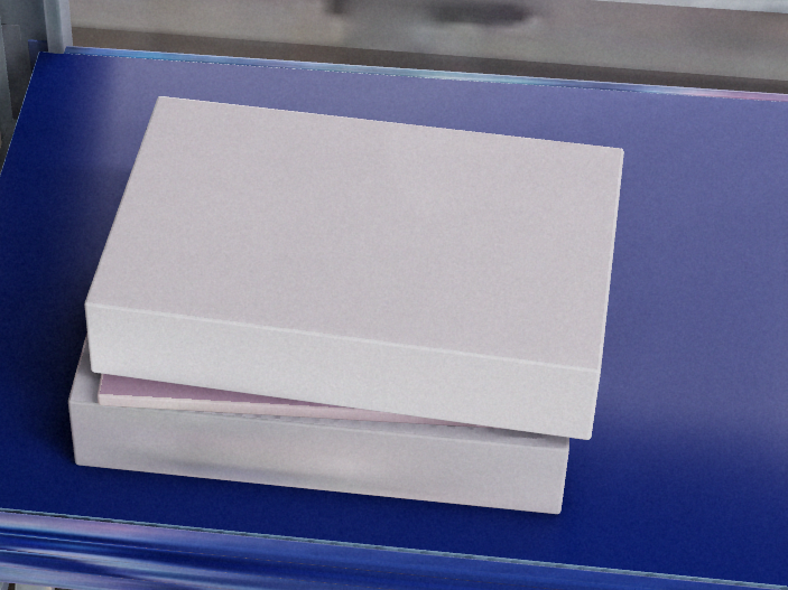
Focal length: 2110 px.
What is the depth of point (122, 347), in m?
1.04
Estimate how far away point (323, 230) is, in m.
1.06
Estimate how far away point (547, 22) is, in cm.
153.4
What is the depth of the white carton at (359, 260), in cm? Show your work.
Actual size ≈ 24.9 cm
Edge pixels: (111, 227), (608, 294)
Size in pixels = √((608 − 111)² + (294 − 227)²) = 501 px
Depth = focal length × actual size ÷ size in pixels = 2110 × 24.9 ÷ 501 = 104.9 cm
